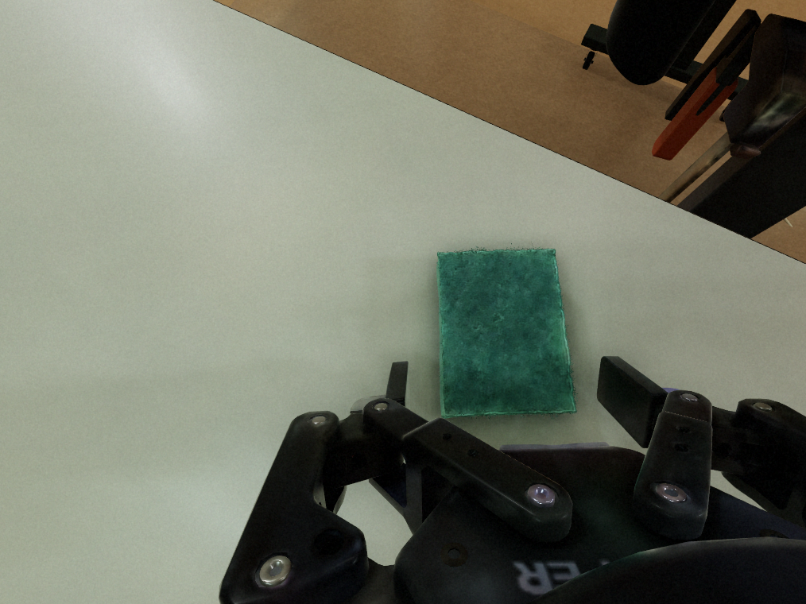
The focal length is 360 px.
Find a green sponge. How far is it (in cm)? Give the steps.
Pixel: (508, 326)
Edge pixels: (501, 249), (509, 415)
Span in pixels = √((509 − 501)² + (415 − 249)²) = 166 px
Physical span ≈ 8.1 cm
Distance from the camera = focal length × physical span / span in pixels = 360 × 8.1 / 166 = 17.6 cm
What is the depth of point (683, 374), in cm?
18.4
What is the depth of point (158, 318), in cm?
18.5
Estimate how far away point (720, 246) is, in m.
0.21
